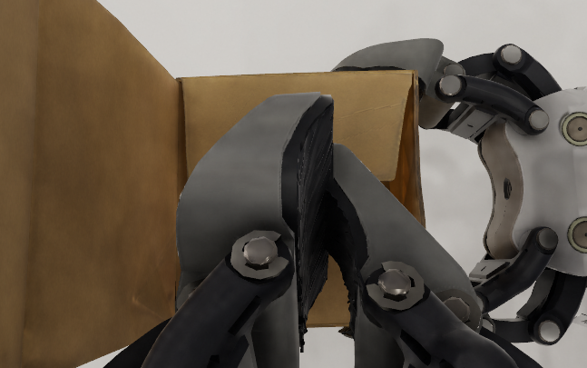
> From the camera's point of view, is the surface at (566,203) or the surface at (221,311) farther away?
surface at (566,203)
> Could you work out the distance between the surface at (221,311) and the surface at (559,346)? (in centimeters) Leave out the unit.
32.1
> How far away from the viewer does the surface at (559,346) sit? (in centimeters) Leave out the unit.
32.8
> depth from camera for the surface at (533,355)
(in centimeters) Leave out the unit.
32.8
